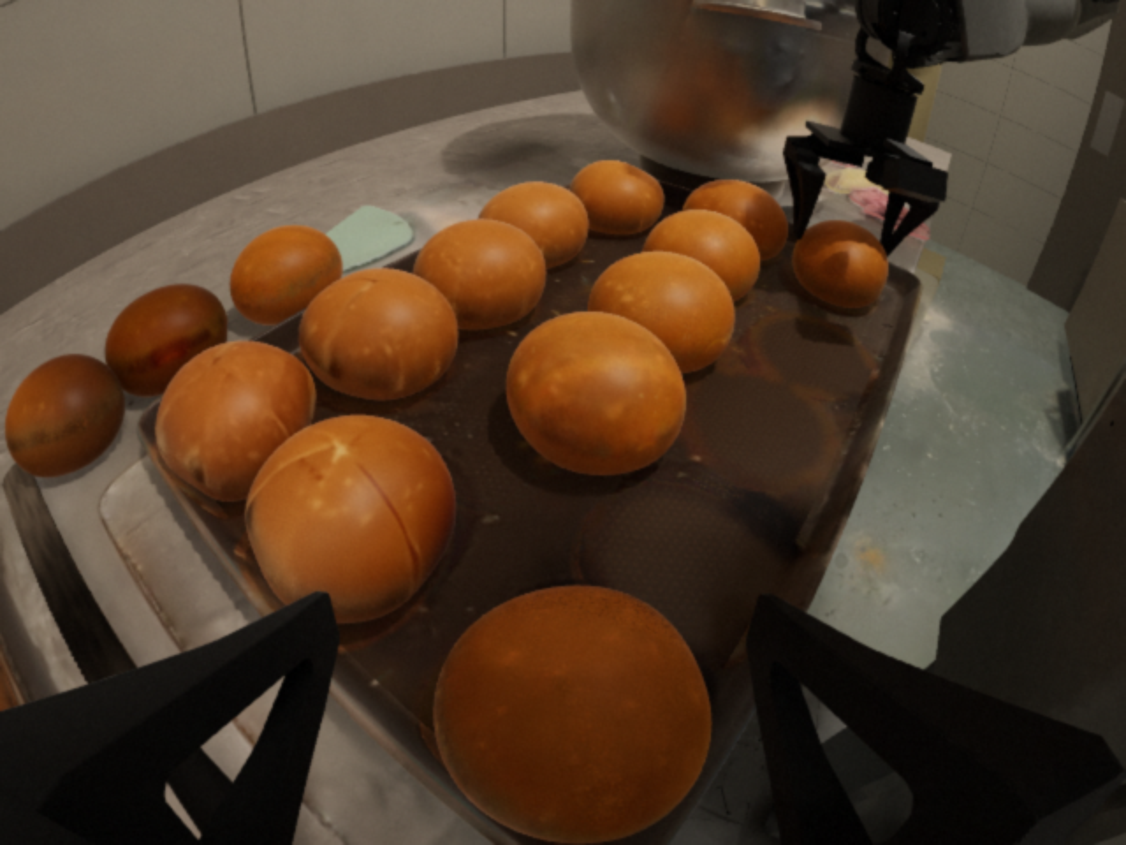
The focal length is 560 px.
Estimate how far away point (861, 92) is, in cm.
34.4
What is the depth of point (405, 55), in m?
0.810
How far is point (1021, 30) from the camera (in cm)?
29.0
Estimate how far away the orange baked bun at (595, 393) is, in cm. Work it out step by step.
Actual size ≈ 9.3 cm
Opposite edges: (506, 393), (685, 393)
Size in the image = 685 - 506 = 179 px
Distance from the camera = focal length × actual size / size in the image = 560 × 9.3 / 179 = 29.1 cm
